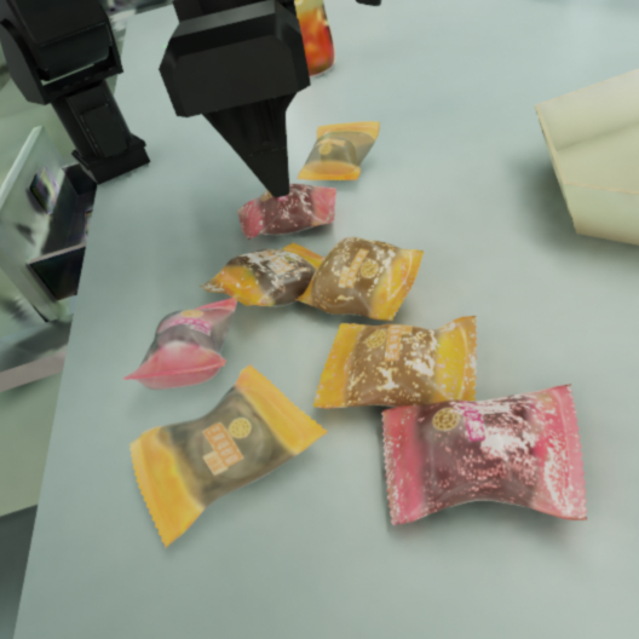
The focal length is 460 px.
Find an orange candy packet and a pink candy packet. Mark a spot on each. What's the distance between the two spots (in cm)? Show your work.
Orange candy packet: pixel (213, 447), depth ≈ 18.9 cm
Pink candy packet: pixel (262, 213), depth ≈ 32.5 cm
Gap in the image plane ≈ 14.5 cm
Depth gap = 32.5 − 18.9 = 13.6 cm
Total distance = √(gap in the image plane² + depth gap²) = √(14.5² + 13.6²) = 19.9 cm
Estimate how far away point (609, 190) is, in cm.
23.8
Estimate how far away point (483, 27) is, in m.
0.61
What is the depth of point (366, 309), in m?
0.25
